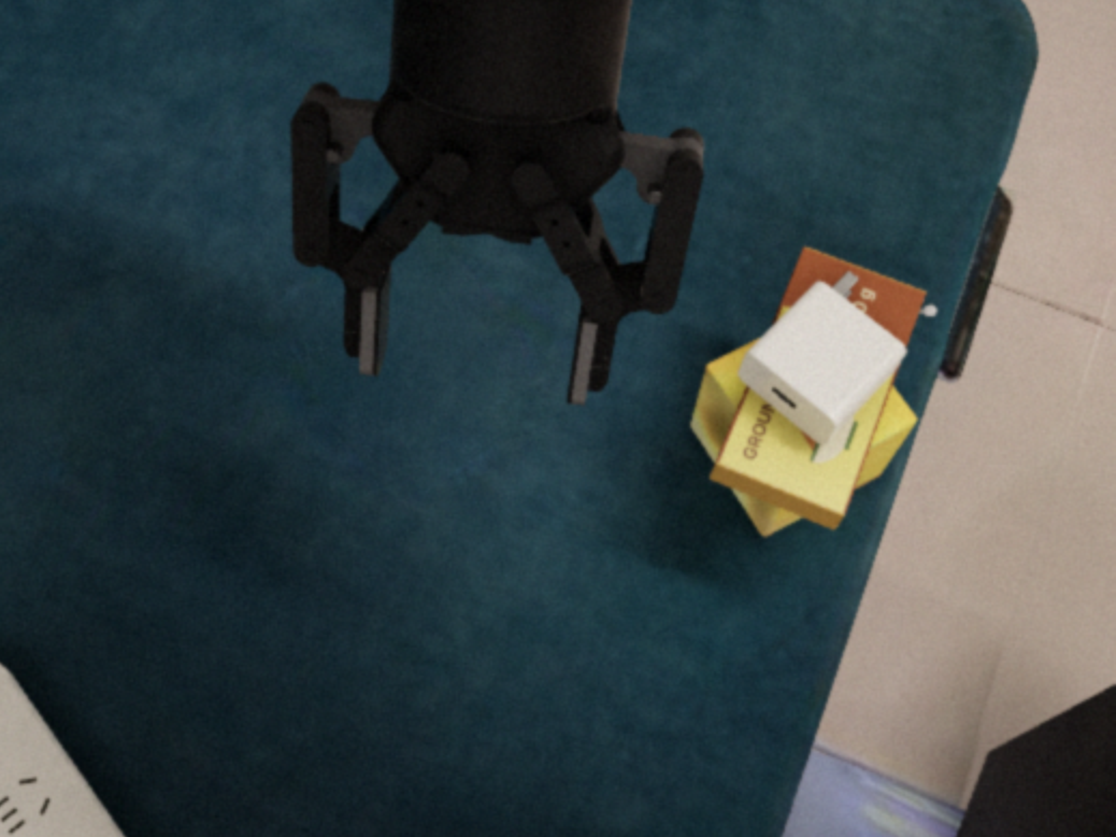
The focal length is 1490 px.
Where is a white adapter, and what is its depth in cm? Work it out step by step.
Pixel: (792, 375)
Edge pixels: (775, 408), (867, 316)
Size in the image = sqrt((867 - 775)^2 + (408 - 316)^2) = 130 px
Actual size: about 5.6 cm
Distance = focal length * actual size / size in the image = 1490 * 5.6 / 130 = 64.2 cm
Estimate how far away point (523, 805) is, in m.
0.684
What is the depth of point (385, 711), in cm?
70.3
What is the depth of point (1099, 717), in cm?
79.9
